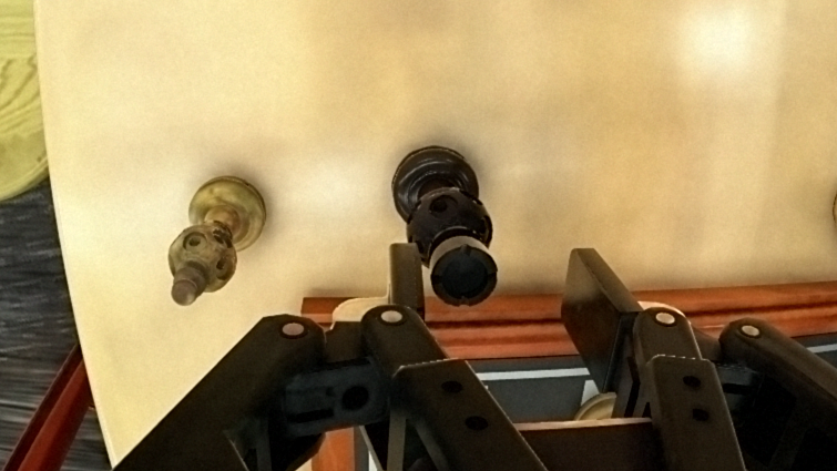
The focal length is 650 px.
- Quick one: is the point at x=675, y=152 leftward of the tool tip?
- no
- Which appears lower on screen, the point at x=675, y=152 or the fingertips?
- the fingertips
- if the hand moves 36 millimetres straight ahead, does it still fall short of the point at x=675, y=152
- yes
